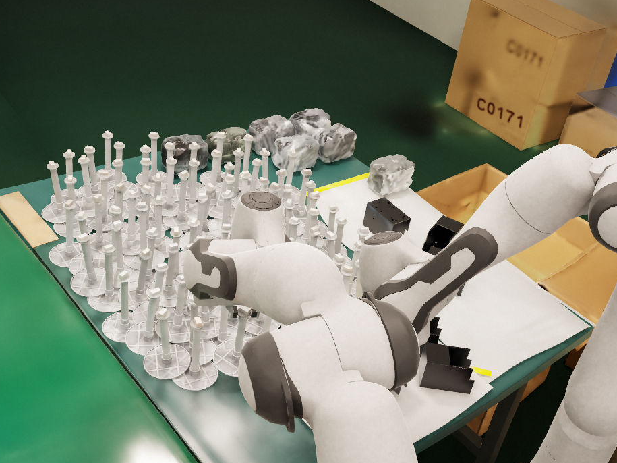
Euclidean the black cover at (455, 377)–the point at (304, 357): 0.8 meters
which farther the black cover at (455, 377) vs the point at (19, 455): the black cover at (455, 377)
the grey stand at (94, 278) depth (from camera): 1.8 meters
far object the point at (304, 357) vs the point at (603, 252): the point at (603, 252)
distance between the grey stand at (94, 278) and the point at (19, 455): 0.5 meters
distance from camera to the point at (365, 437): 0.8 meters
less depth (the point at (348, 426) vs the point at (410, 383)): the point at (348, 426)
